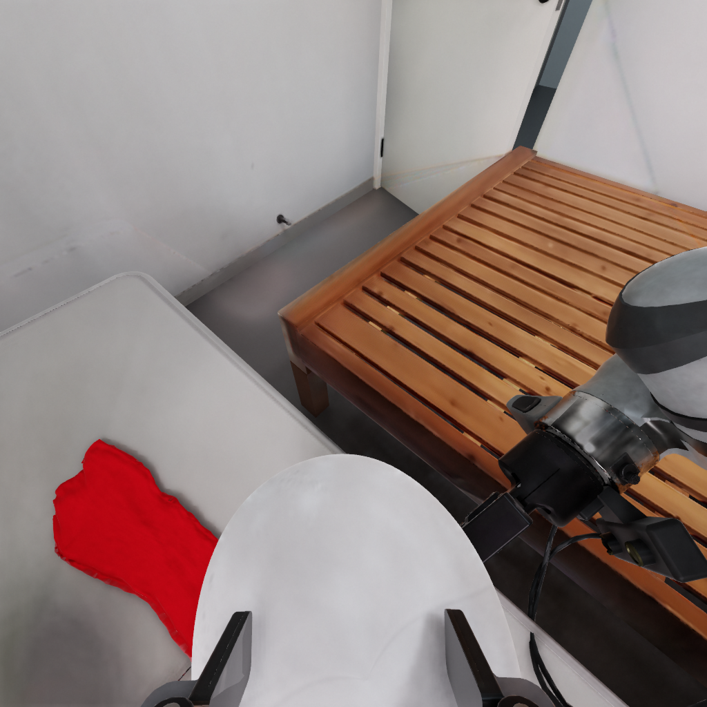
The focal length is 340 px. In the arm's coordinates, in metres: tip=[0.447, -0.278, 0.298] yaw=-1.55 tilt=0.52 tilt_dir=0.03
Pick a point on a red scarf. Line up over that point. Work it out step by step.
Red scarf: pixel (140, 522)
Going straight down, the gripper lands at: (352, 611)
Offset right in the picture ≈ -0.242 m
Offset up in the picture ≈ 0.081 m
Picture right, in the arm's axes = (cos(yaw), sin(yaw)) = (cos(-1.55), sin(-1.55)) = (0.021, -1.000)
Picture up, in the arm's axes = (-sin(yaw), cos(yaw)) = (1.000, 0.021)
Move = offset right × picture right + offset up × picture up = -0.242 × (0.021, -1.000) + 0.081 × (1.000, 0.021) = (0.076, 0.244) m
New position = tip + move = (0.447, -0.278) + (0.076, 0.244) = (0.523, -0.034) m
Distance to move = √(0.076² + 0.244²) = 0.256 m
Lined up already (within 0.02 m)? 0.256 ≥ 0.02, so no
